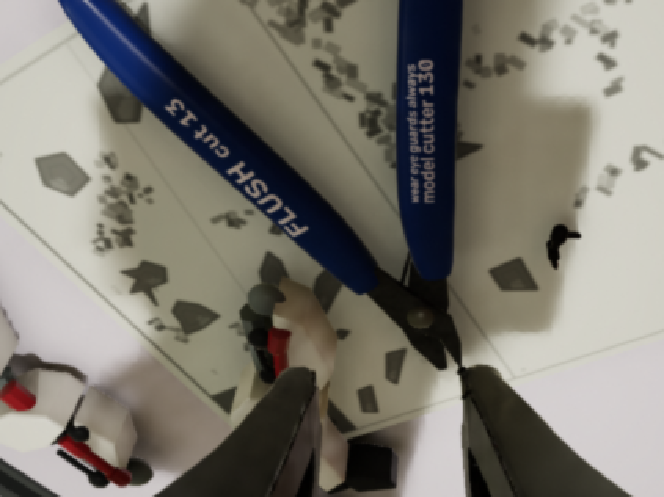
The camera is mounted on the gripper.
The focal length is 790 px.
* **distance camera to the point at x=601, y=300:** 19.8 centimeters
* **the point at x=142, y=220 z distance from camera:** 19.9 centimeters
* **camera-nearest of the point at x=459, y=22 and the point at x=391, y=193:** the point at x=459, y=22
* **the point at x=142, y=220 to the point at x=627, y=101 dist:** 11.8 centimeters
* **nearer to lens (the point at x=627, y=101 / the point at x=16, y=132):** the point at x=627, y=101
